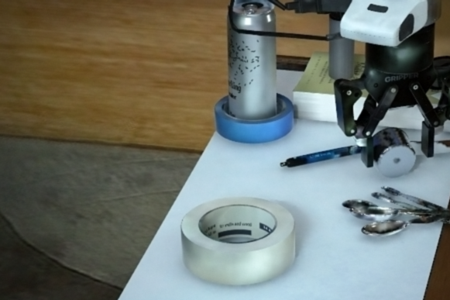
| the blue pen near [297, 162] ↔ the cream tape roll near [250, 211] distance | 0.6 feet |
| width of the cream tape roll near [250, 211] in scene | 0.4 feet |
| the cream tape roll near [250, 211] camera distance | 5.5 feet |
